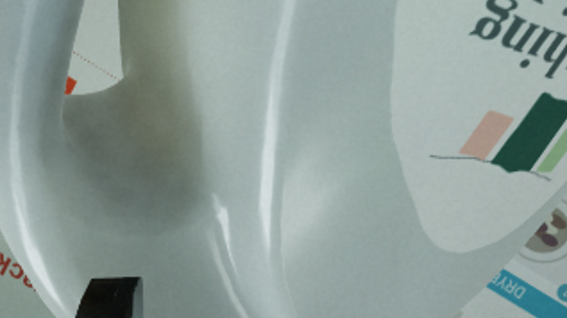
nearer of the spot at (369, 304) and the spot at (56, 202):
spot at (56, 202)
the spot at (321, 311) depth estimate (cm):
28
the spot at (188, 45) z distance from camera (cm):
25
Distance (the spot at (27, 72), the spot at (369, 304)) (cm):
11
